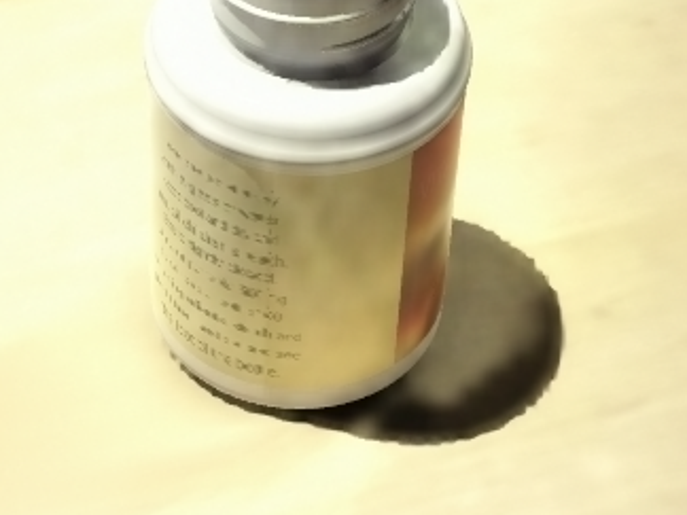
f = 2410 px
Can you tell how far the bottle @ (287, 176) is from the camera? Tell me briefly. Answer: The depth is 39.6 centimetres.
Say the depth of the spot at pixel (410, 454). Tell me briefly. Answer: About 43.9 centimetres from the camera.
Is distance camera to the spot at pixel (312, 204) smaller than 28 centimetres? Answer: No.
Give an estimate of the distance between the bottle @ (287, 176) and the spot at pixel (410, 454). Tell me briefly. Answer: Looks like 6.8 centimetres.
